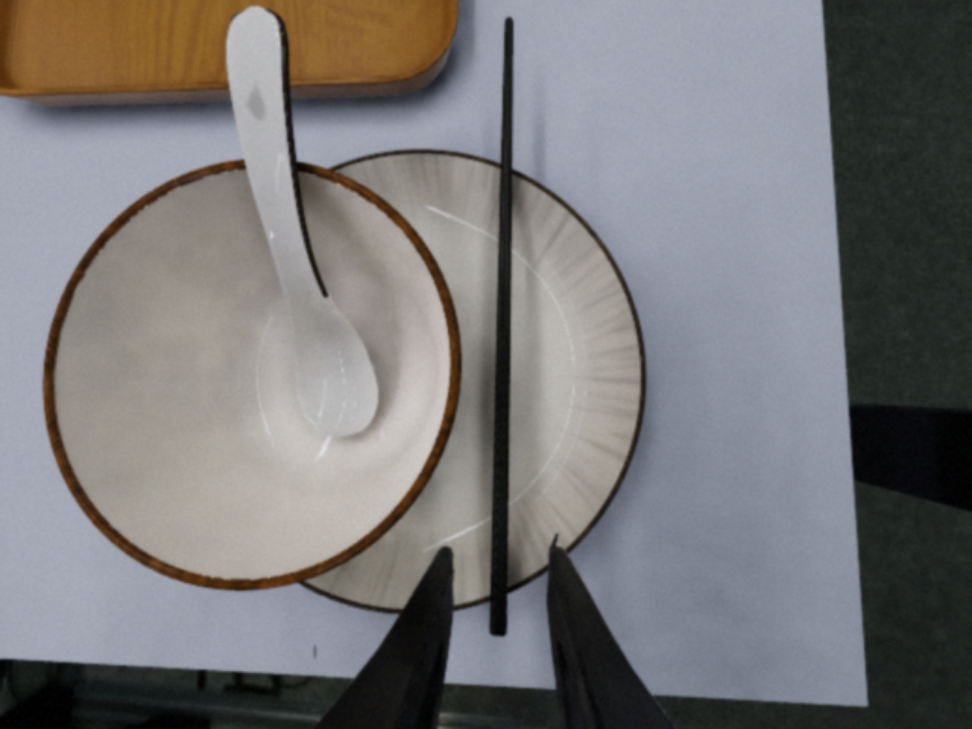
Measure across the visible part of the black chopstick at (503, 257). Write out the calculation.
True size: about 23.7 cm
Opposite edges: (497, 636), (508, 16)
Apparent size = sqrt((508 - 497)^2 + (636 - 16)^2) = 620 px
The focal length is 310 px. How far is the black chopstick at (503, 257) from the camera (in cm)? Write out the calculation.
Distance from the camera = focal length * true size / apparent size = 310 * 23.7 / 620 = 11.8 cm
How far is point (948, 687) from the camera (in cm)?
68.2
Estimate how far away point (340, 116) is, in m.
0.167
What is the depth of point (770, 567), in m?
0.141
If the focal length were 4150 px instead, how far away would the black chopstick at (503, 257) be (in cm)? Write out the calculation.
Distance from the camera = focal length * true size / apparent size = 4150 * 23.7 / 620 = 158.6 cm
